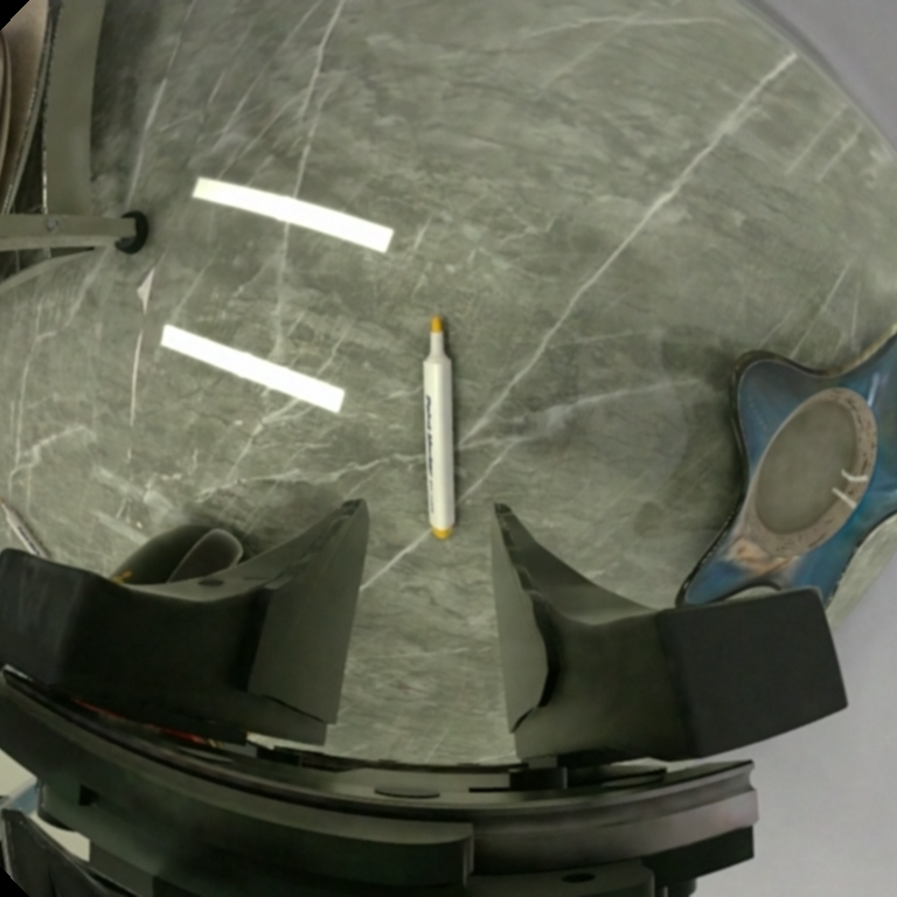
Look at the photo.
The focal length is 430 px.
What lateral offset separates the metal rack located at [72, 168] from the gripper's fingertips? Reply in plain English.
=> The left/right displacement of the metal rack located at [72, 168] relative to the tool tip is 19.5 cm left.
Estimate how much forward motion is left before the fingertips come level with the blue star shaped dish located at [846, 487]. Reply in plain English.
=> The fingertips would draw level with the blue star shaped dish located at [846, 487] after a forward move of 3.9 cm.
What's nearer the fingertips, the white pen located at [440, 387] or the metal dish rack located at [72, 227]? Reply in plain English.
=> Weighing the white pen located at [440, 387] against the metal dish rack located at [72, 227], the one closer to the hand is the white pen.
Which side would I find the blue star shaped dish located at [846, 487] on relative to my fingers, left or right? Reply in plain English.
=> To grasp the blue star shaped dish located at [846, 487], the jaws have to slide right.
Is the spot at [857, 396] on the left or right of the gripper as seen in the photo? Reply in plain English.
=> In the photo, the spot at [857, 396] is found to the right of the gripper.
